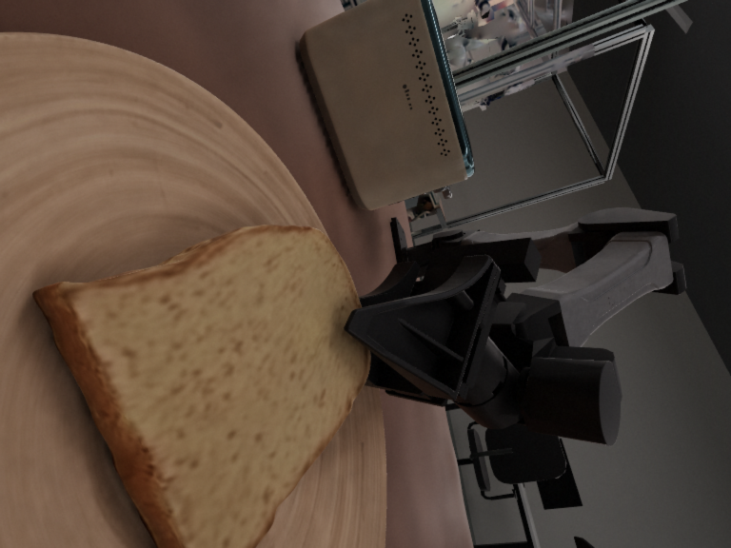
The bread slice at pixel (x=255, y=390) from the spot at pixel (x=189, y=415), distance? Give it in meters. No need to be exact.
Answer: 0.03 metres
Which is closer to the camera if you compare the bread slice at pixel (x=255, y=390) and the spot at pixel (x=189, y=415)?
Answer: the spot at pixel (x=189, y=415)
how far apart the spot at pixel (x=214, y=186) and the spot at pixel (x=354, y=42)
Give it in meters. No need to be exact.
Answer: 0.36 metres
